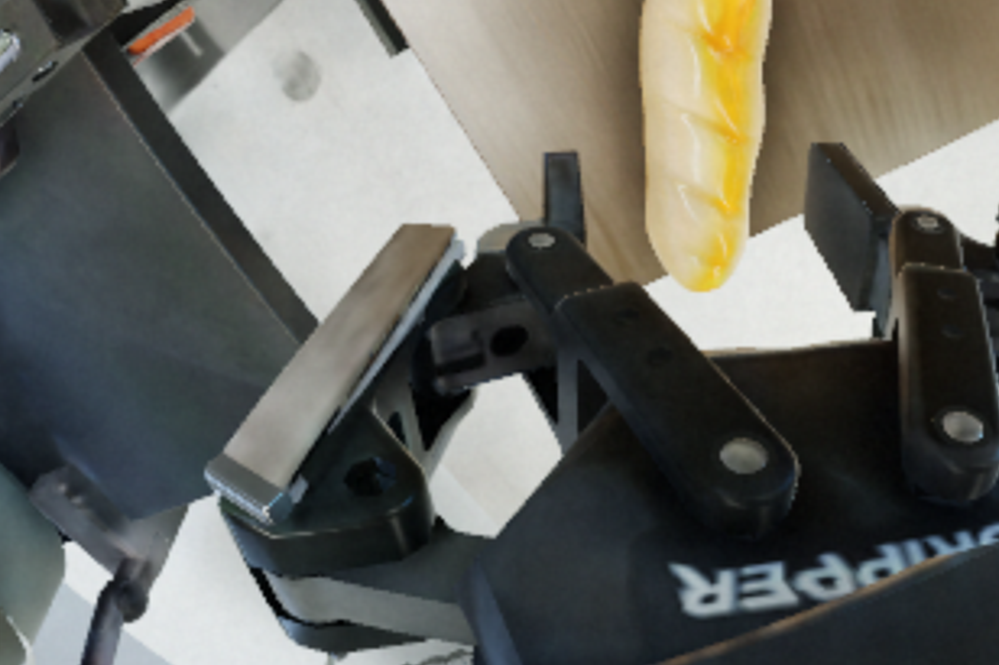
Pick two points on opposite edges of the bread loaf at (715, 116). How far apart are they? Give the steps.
True size: about 3.2 cm
Endpoints: (645, 112), (765, 120)
Apparent size = sqrt((765 - 645)^2 + (120 - 112)^2) = 120 px
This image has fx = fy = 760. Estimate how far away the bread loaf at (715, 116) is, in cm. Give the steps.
Distance = focal length * true size / apparent size = 760 * 3.2 / 120 = 20.3 cm
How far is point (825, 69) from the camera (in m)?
0.204
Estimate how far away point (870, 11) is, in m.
0.195
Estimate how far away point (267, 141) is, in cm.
97.8
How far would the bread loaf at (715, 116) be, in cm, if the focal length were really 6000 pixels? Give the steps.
Distance = focal length * true size / apparent size = 6000 * 3.2 / 120 = 160.0 cm
